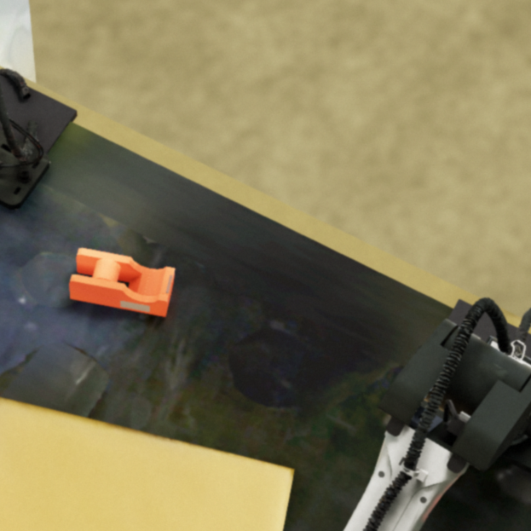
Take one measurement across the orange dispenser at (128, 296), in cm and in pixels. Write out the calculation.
Physical size ≈ 9.8 cm
Edges: (69, 285), (167, 304)
Size in the image = √((167 − 69)² + (304 − 285)²) = 100 px
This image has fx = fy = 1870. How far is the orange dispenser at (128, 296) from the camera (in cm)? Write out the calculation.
Depth = focal length × physical size ÷ size in the image = 1870 × 9.8 ÷ 100 = 183.3 cm
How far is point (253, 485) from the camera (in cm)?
172.2
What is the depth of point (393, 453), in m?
1.362
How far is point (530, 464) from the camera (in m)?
1.761
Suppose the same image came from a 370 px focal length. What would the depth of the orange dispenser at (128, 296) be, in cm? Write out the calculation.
Depth = focal length × physical size ÷ size in the image = 370 × 9.8 ÷ 100 = 36.3 cm
